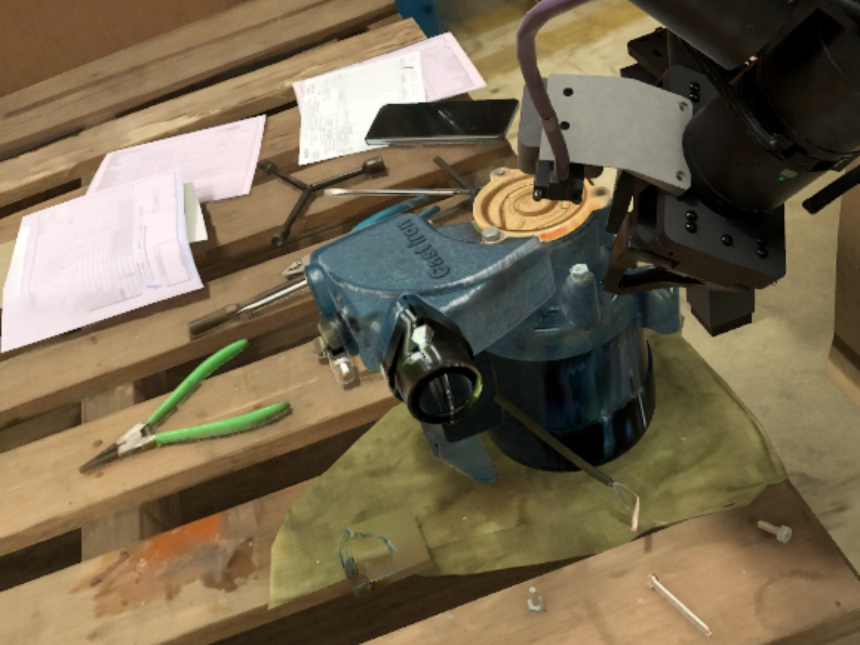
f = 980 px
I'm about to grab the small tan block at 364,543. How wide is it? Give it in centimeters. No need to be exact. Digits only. 6
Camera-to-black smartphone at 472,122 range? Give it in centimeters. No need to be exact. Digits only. 105
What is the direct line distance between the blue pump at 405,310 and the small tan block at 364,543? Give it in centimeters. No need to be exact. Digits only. 21
